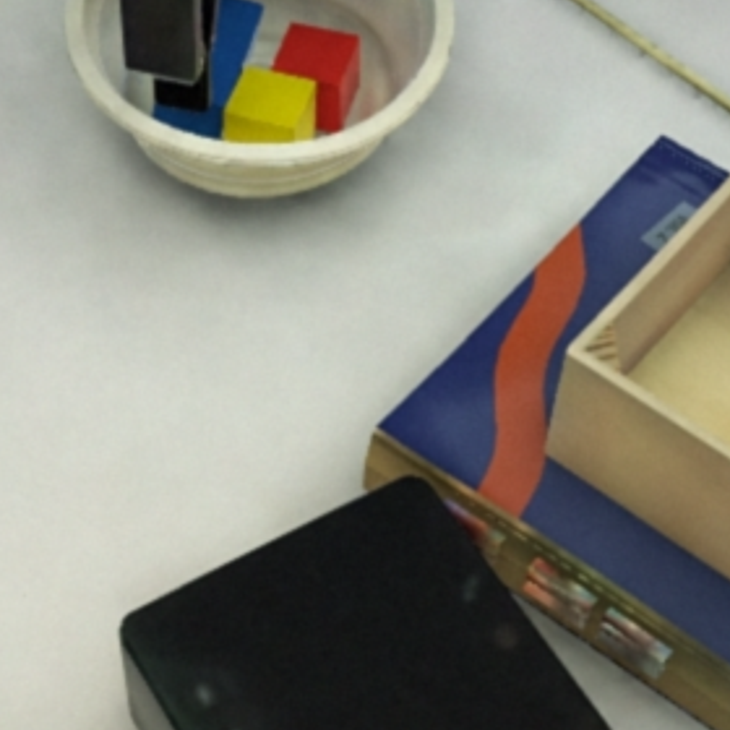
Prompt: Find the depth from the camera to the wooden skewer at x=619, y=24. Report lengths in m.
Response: 0.887 metres.

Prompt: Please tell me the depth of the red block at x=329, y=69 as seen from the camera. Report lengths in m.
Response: 0.822 metres.

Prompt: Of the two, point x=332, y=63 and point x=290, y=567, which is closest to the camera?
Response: Point x=290, y=567.

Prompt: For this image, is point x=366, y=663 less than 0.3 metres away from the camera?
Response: No.

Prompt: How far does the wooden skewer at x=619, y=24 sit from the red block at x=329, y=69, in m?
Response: 0.142 metres.

